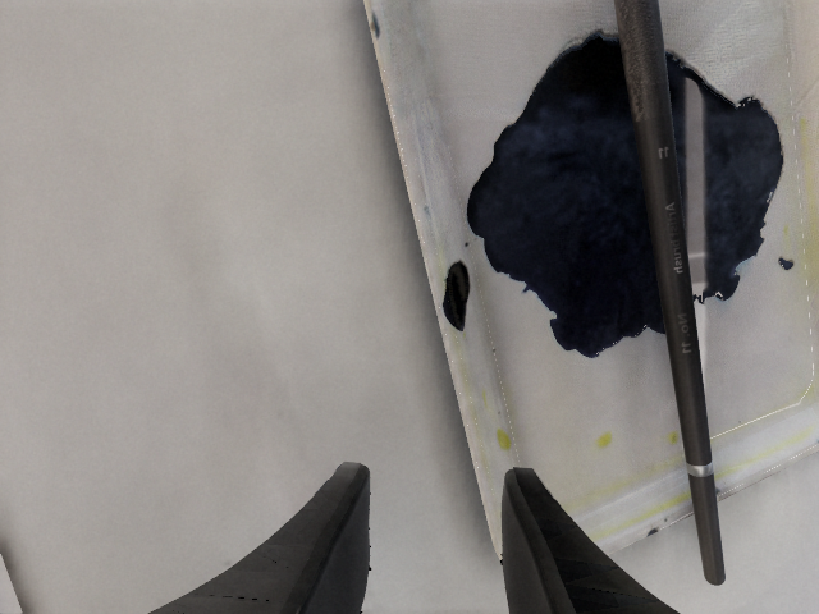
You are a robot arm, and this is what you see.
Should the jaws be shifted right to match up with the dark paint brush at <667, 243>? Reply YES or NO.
YES

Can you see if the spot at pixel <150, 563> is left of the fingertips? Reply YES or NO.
YES

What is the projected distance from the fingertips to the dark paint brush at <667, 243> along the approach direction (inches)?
It's 4.0in.

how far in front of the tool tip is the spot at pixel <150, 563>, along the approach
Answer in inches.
Roughly 1.6in.

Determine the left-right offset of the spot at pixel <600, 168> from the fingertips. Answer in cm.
Looks like 5.8cm to the right.

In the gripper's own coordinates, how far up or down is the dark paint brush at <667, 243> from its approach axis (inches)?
Move the gripper 1.6in up.

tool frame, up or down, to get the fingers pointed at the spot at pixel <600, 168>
To aim directly at the spot at pixel <600, 168>, the end effector must shift, in its own frame, up.

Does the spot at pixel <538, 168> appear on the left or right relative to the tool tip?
The answer is right.

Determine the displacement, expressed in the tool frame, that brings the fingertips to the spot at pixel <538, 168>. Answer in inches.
Move 1.3in to the right, 2.6in up and 4.1in forward.

